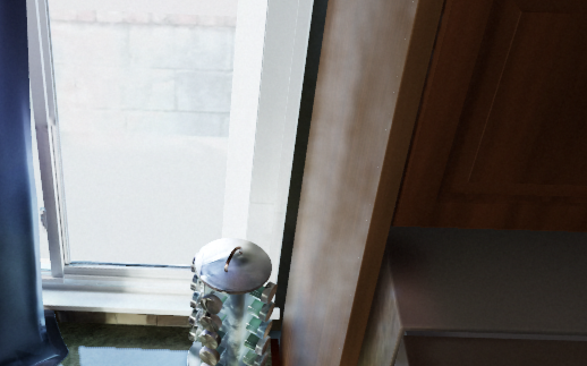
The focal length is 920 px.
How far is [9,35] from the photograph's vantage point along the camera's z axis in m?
1.587

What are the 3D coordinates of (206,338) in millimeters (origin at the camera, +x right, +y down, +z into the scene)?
(-185, 332, 1940)

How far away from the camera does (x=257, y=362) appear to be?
204.1 centimetres

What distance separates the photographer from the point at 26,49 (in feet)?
5.363

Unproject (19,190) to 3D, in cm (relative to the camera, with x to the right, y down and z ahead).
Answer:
(-55.2, 1.5, 180.4)

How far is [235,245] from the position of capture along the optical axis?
1960 millimetres

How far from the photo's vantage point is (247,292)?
73.54 inches

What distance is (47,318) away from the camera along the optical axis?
2.087 metres

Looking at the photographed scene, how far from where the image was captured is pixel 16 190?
5.905ft

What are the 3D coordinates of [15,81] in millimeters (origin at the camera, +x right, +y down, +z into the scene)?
(-511, -189, 1652)

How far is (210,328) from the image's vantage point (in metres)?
1.915

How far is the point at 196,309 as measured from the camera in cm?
205.6
